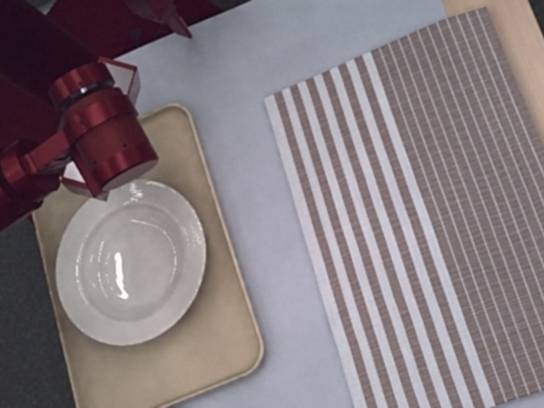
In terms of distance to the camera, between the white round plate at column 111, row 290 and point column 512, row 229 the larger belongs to the white round plate at column 111, row 290.
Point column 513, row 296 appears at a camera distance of 95.3 centimetres.
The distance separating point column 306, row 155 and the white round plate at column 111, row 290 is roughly 30.7 centimetres.
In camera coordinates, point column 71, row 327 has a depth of 113.8 centimetres.
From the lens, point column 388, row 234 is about 102.2 centimetres away.
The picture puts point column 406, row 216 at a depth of 102.0 centimetres.
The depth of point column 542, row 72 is 102.9 centimetres.
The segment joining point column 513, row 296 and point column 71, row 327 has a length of 56.5 centimetres.
